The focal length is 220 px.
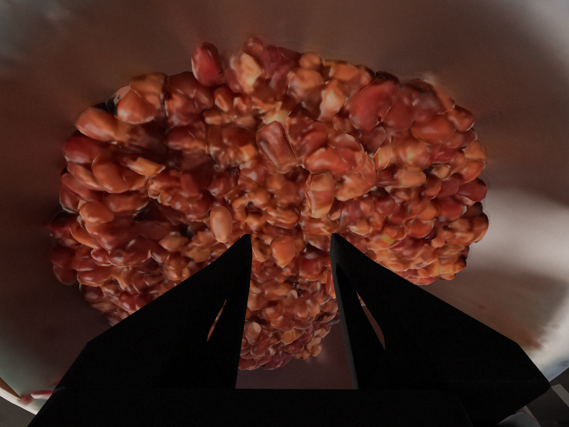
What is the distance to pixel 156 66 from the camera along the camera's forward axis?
0.482ft

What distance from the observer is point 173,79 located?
15.0 cm

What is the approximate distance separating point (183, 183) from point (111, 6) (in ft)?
0.355

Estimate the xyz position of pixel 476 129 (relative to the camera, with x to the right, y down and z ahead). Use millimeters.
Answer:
(133, -59, 155)

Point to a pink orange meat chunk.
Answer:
(323, 189)

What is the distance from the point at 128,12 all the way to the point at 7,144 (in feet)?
0.344

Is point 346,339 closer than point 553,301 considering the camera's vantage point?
Yes

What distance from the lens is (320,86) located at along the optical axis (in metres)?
0.155

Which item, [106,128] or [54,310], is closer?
[106,128]

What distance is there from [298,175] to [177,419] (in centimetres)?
16.1

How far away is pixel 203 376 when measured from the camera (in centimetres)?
5.8

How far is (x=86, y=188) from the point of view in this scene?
16.3cm

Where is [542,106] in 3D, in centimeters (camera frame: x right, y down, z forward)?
(12.3, -5.2, 10.7)

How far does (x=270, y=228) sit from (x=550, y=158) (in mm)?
182

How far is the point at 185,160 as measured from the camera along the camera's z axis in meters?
0.177

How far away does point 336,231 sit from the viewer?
0.204 m

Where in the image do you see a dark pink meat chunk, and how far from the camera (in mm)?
[271, 138], 148 mm

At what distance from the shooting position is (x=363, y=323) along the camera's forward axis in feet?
0.305

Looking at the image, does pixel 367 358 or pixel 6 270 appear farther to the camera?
pixel 6 270
